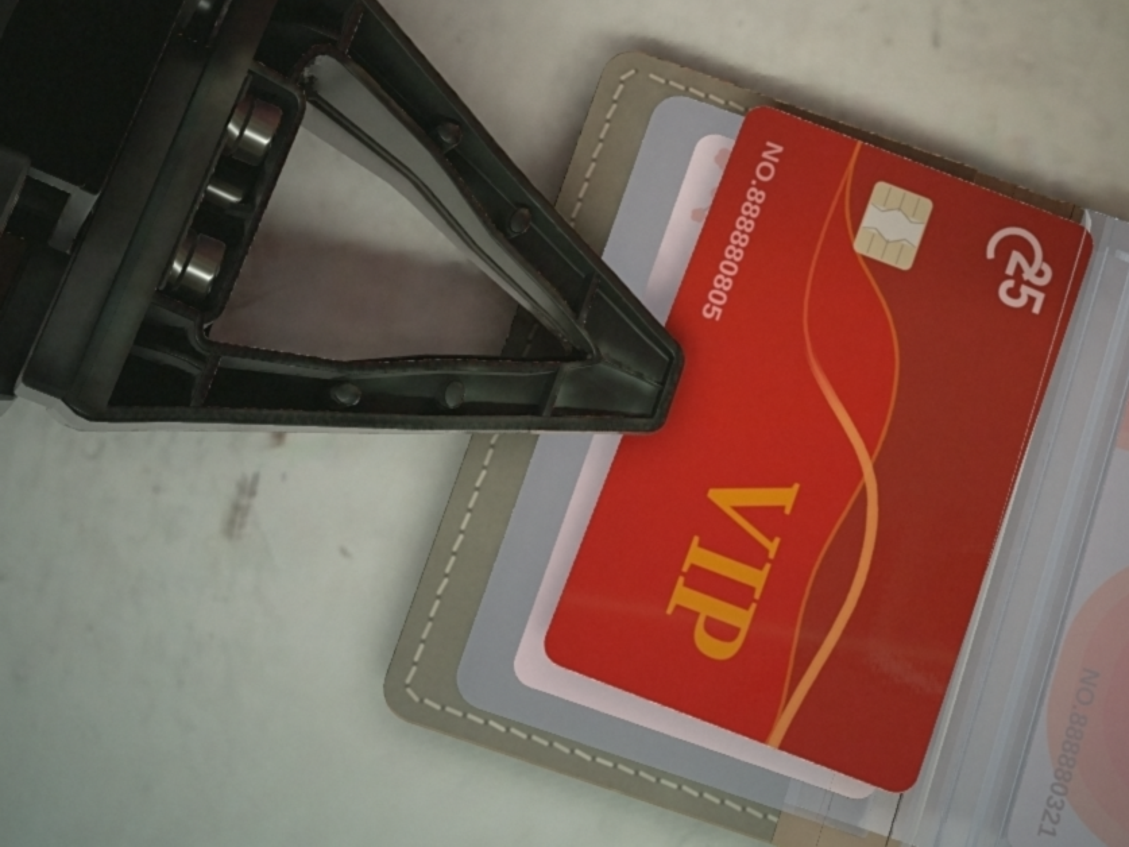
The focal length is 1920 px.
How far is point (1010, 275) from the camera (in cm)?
27.6
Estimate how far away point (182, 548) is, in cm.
28.7
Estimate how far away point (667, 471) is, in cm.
26.6
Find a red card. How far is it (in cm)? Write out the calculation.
Location: (924, 370)
Endpoints: (722, 729), (935, 170)
Size in the image = sqrt((935 - 722)^2 + (729 - 170)^2) = 598 px
Real size: about 8.5 cm
Depth = focal length * real size / size in the image = 1920 * 8.5 / 598 = 27.3 cm
